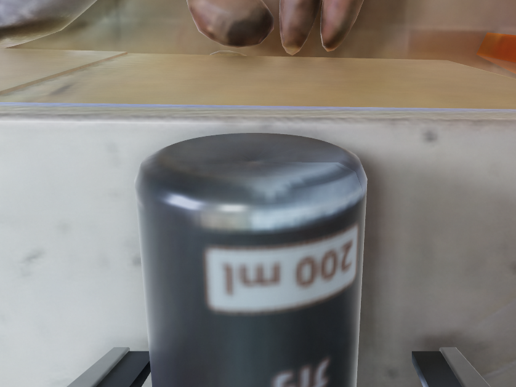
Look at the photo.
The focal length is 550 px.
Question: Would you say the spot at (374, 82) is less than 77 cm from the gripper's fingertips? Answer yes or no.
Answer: Yes

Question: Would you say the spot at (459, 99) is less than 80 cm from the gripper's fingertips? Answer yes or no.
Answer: Yes

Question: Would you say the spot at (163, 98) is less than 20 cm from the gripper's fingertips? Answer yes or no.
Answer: No

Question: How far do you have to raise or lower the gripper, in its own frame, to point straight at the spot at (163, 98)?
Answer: 9.9 cm up

